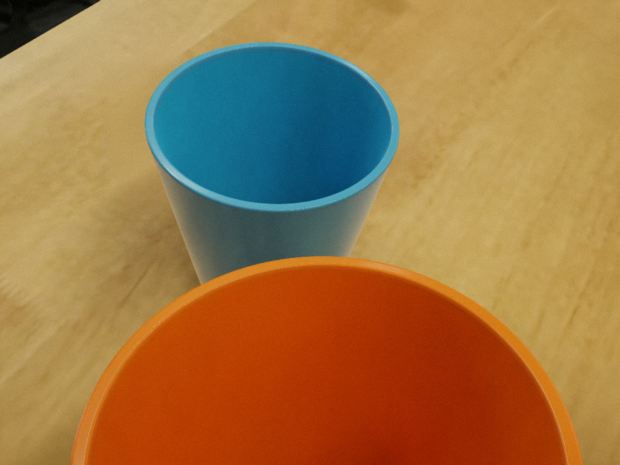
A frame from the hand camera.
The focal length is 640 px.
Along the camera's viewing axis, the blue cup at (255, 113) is 9.3 inches out.
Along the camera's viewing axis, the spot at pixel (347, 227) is 7.7 inches out.
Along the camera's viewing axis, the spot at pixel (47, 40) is 13.8 inches out.
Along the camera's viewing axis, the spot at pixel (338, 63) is 8.6 inches out.
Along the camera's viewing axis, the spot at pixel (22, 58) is 13.3 inches out.
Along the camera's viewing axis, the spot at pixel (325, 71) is 8.7 inches out.
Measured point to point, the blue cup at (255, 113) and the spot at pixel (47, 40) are 7.0 inches apart.
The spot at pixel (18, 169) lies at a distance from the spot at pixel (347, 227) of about 6.7 inches.
